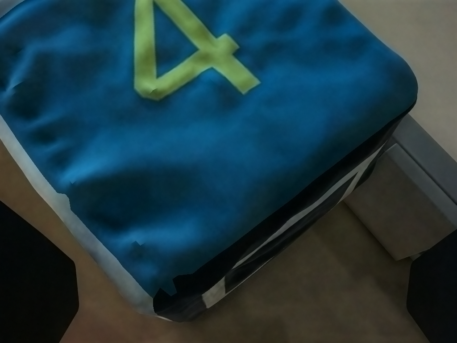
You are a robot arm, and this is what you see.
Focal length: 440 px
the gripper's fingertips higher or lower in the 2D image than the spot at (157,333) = higher
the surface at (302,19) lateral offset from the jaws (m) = 0.014 to the right
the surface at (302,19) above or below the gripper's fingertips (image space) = above
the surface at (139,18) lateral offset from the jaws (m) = 0.023 to the left
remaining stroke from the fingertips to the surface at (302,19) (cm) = 1.6
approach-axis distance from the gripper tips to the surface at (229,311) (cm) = 5.0
